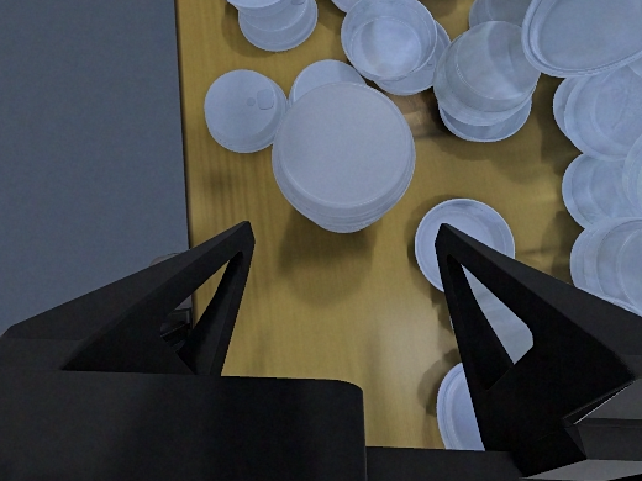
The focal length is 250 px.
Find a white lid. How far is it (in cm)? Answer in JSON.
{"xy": [484, 93], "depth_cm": 19.7}
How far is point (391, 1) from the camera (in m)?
0.23
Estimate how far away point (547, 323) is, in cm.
5.7
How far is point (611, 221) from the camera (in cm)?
19.7
